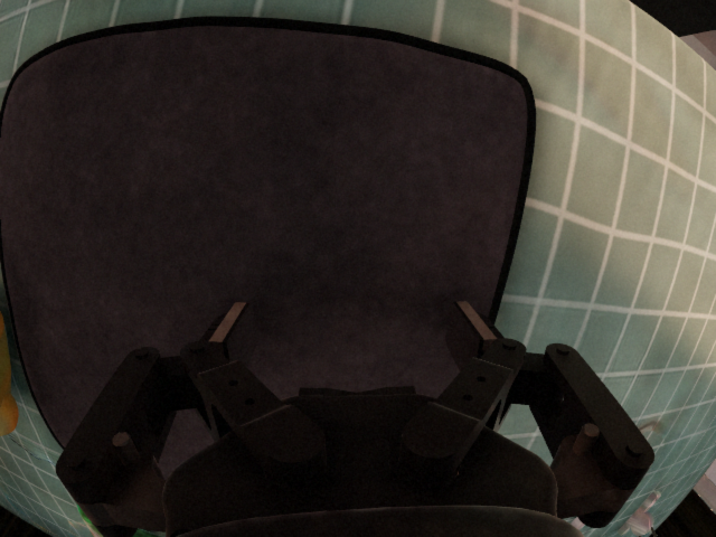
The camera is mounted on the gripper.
What is the projected distance from the fingertips to the spot at pixel (x=633, y=68) along the approach direction?
9 millimetres
Sideways and up-down adjustment to point the claw at the spot at pixel (x=502, y=47)?
Right by 69 millimetres; up by 125 millimetres
What is the projected distance from the fingertips to the spot at pixel (x=686, y=394) along the approach direction?
11 millimetres
Where's the spot at pixel (x=633, y=68) relative to the claw, left or right?
Right
